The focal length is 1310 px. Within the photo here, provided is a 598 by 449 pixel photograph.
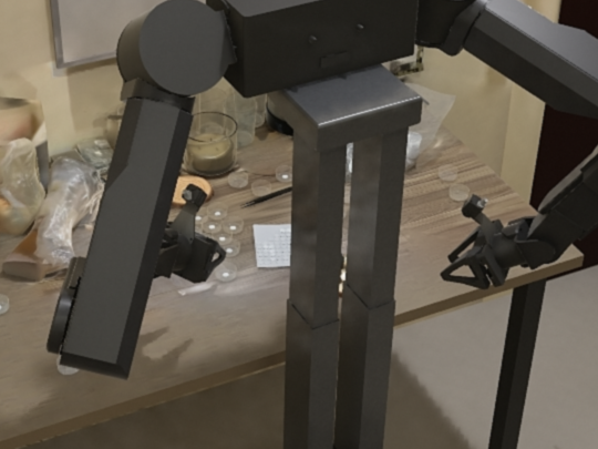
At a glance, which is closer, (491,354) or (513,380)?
(513,380)

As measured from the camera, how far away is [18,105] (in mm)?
2307

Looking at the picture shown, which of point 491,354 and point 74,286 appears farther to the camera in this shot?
point 491,354

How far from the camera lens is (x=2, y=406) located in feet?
6.572

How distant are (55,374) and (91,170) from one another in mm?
477

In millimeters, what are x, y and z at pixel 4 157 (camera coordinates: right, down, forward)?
(-510, -115, 2276)

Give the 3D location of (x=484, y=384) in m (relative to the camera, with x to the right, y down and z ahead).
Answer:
(0.444, 0.382, 3.140)

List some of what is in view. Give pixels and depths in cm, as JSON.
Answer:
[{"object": "clear cylindrical container", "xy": [197, 154], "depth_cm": 248.2}]

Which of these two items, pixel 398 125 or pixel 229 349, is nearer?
pixel 398 125

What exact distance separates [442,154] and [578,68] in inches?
34.19

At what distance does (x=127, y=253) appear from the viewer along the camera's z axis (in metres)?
1.583

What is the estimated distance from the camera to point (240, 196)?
8.076ft

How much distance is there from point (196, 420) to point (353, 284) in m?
1.208

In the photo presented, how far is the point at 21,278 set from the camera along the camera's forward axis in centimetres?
225.1

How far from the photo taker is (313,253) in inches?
69.85

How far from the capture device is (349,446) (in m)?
2.084

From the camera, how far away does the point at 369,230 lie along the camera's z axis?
1.819m

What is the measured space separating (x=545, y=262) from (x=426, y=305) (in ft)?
0.933
